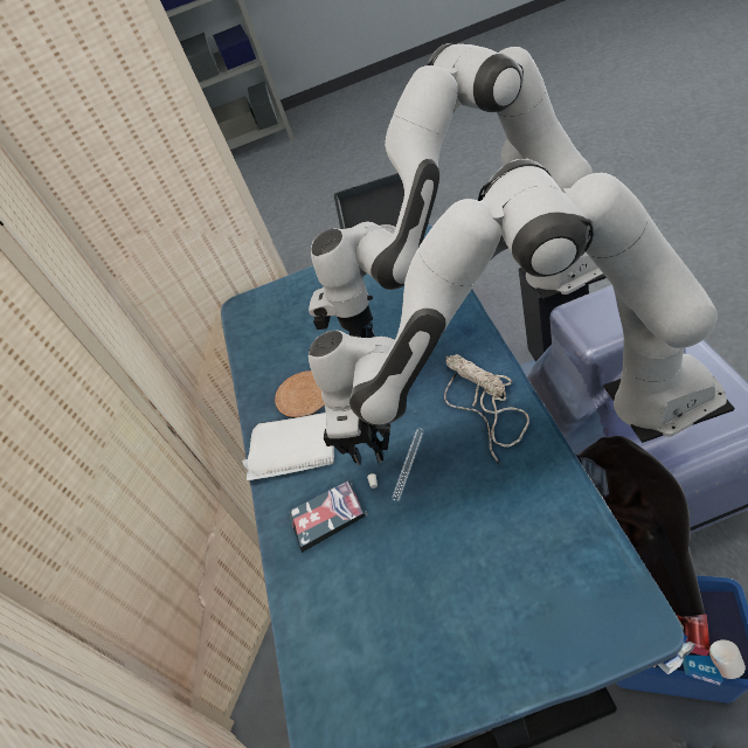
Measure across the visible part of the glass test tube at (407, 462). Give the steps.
Real size ≈ 18.6 cm
Endpoints: (394, 501), (420, 427)
Apparent size = √((420 - 394)² + (501 - 427)²) = 78 px
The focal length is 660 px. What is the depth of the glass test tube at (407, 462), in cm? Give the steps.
Depth = focal length × real size / apparent size = 660 × 18.6 / 78 = 157.4 cm
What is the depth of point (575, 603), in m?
1.188
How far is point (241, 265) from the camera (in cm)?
204.7
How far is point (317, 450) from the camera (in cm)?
156.2
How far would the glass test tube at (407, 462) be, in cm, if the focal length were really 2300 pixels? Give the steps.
Depth = focal length × real size / apparent size = 2300 × 18.6 / 78 = 548.5 cm
